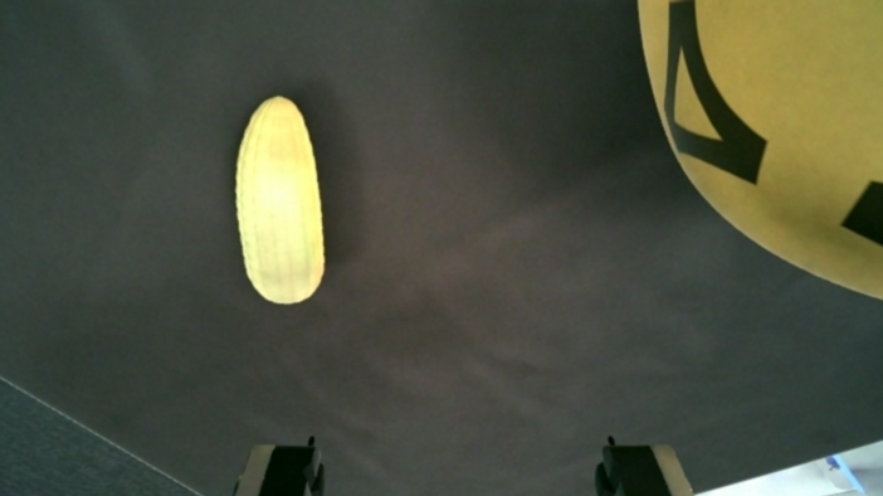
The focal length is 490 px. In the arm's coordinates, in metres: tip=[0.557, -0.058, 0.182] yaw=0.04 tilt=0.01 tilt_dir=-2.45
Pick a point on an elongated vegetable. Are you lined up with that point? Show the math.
Elongated vegetable: at (284, 217)
Where the gripper would land: (452, 214)
Gap right in the image ≈ -0.063 m
Gap up in the image ≈ 0.017 m
Image right, in the arm's axes = (cos(yaw), sin(yaw)) = (cos(0.04), sin(0.04)) = (0.999, 0.040)
Image up, in the arm's axes = (-sin(yaw), cos(yaw)) = (-0.040, 0.999)
Move = gap right · image right + gap up · image up = -0.063 · (0.999, 0.040) + 0.017 · (-0.040, 0.999) = (-0.064, 0.014) m
New position = tip + move = (0.557, -0.058) + (-0.064, 0.014) = (0.493, -0.044) m
Length of the move = √((-0.064)² + 0.014²) = 0.066 m
Lined up (within 0.02 m)? 0.066 ≥ 0.02, so no
